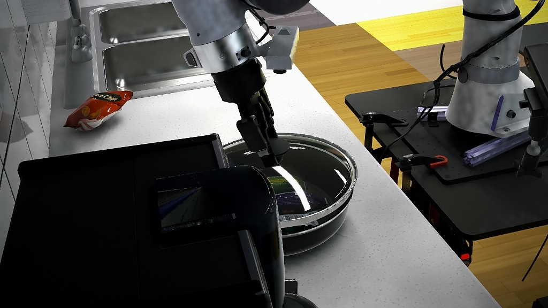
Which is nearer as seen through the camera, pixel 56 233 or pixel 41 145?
pixel 56 233

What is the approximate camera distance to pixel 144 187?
0.487 m

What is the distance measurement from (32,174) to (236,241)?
209 mm

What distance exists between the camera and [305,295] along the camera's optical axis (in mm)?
867

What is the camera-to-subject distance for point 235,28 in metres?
0.847

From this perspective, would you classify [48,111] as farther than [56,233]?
Yes

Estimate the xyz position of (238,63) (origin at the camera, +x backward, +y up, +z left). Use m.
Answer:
(-0.863, 0.131, 0.052)

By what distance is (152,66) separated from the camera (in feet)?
6.096

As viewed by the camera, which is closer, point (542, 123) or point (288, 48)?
point (542, 123)

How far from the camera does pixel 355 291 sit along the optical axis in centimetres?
86.9

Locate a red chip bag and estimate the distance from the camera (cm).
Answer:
(88, 116), 131.0 cm

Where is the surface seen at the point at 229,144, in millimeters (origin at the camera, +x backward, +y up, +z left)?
(-1094, 18, 81)

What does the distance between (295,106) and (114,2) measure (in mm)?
1095

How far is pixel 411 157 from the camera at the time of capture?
3.910 ft

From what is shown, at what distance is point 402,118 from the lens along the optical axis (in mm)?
1383

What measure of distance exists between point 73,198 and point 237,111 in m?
0.914

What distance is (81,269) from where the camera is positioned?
407 mm

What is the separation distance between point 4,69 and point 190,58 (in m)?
0.298
